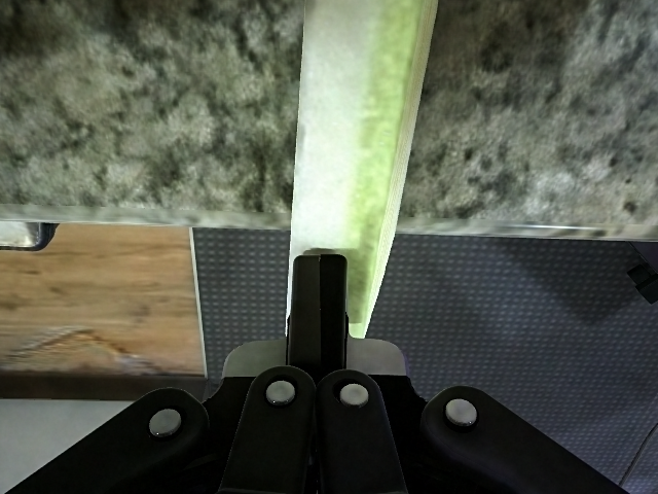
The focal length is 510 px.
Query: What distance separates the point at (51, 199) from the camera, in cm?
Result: Maybe 18.7 centimeters.
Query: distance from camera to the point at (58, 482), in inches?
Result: It's 2.9 inches away.
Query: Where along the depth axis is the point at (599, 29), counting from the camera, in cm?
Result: I'd estimate 15.9 centimeters.
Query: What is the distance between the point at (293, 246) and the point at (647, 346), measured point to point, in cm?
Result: 181.9 centimeters or so.
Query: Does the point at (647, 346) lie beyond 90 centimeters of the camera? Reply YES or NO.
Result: YES
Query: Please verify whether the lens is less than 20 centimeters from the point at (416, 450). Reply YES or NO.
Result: YES
